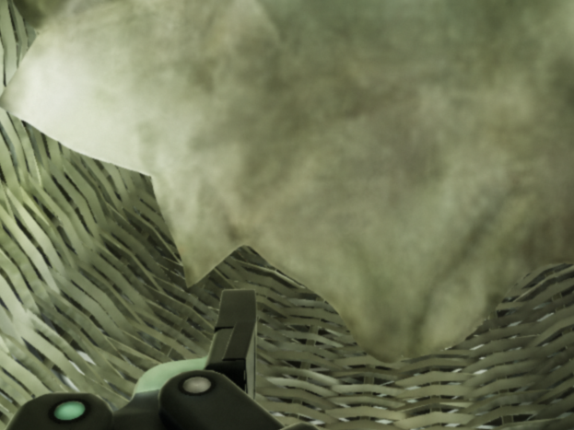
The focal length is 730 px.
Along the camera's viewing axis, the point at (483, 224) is 0.204m out.
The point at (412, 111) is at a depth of 0.198m.
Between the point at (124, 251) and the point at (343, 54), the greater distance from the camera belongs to the point at (124, 251).
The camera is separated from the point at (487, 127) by 0.196m.
